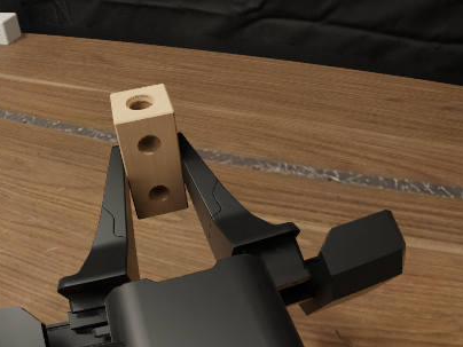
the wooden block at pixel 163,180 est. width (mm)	26
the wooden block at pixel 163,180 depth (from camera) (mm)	207
